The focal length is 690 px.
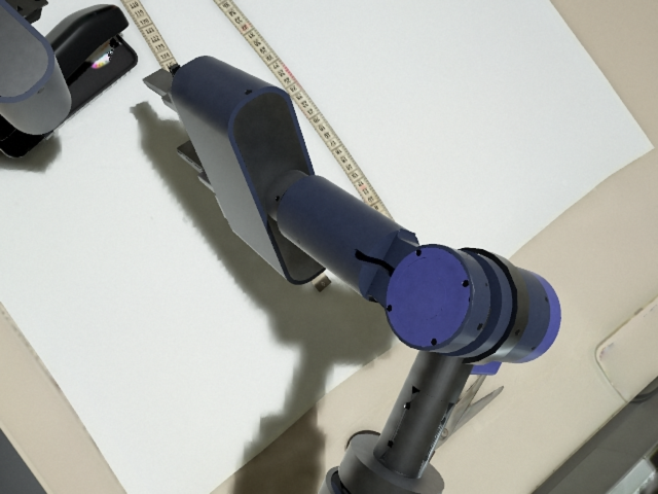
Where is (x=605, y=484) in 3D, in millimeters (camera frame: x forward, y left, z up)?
(641, -258, -222)

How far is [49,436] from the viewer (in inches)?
23.34

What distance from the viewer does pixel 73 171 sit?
0.64m

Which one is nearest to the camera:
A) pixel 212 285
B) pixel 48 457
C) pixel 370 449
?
pixel 370 449

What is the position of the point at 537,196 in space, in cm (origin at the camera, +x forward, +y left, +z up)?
(76.8, -23.3, 5.7)

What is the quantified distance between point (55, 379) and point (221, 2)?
403 millimetres

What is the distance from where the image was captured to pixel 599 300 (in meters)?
0.77

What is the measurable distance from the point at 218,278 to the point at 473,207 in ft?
0.94

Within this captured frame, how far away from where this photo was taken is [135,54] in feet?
2.19

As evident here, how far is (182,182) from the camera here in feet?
2.18

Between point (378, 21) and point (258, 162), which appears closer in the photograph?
point (258, 162)

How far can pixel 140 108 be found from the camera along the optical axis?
0.67m

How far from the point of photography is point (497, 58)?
31.03 inches

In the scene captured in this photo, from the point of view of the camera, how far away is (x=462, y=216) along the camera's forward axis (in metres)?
0.74

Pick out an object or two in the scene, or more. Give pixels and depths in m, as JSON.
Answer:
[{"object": "cream measuring tape", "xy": [373, 200], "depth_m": 0.711}]

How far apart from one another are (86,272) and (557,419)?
49.9cm

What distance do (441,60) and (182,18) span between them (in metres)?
0.28

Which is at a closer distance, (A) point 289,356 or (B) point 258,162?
(B) point 258,162
